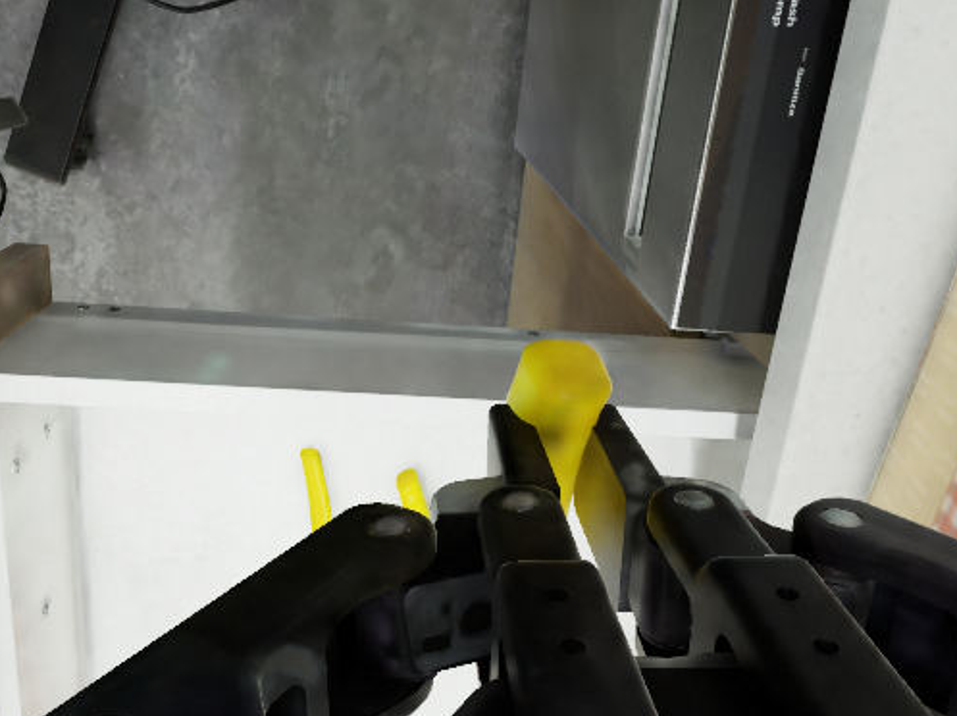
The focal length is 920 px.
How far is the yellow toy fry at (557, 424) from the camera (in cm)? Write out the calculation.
Physical size ≈ 1.4 cm
Edge pixels: (512, 409), (589, 435)
Apparent size = √((589 − 512)² + (435 − 409)²) = 81 px
Depth = focal length × physical size / apparent size = 920 × 1.4 / 81 = 15.9 cm
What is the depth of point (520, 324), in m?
1.034
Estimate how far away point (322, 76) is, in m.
1.120
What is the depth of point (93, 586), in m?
0.542
